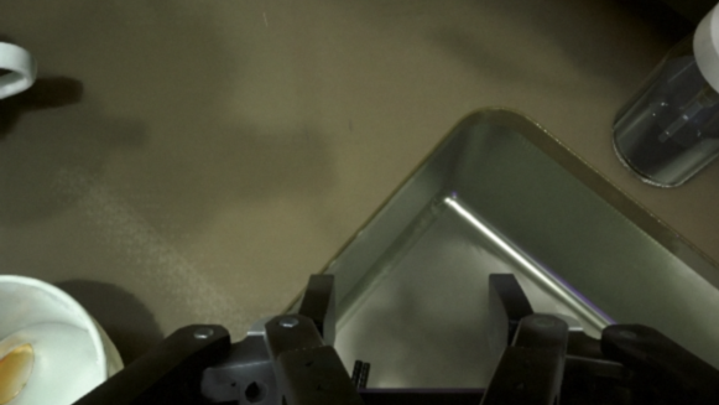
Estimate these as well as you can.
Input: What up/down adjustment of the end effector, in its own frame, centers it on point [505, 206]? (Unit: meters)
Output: 0.051 m down
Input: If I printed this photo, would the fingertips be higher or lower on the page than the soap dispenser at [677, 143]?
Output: lower
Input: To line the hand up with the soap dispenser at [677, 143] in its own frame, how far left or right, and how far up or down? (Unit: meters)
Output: 0.143 m to the right / 0.025 m up
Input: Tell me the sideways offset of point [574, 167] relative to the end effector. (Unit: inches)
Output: 4.1 in to the right
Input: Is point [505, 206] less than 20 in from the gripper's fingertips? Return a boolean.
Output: true
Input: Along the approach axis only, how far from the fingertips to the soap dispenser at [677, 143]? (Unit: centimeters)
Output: 15.6 cm
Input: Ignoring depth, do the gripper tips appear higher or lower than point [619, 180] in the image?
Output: lower
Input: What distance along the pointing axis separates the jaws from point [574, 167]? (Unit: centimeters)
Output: 21.4 cm
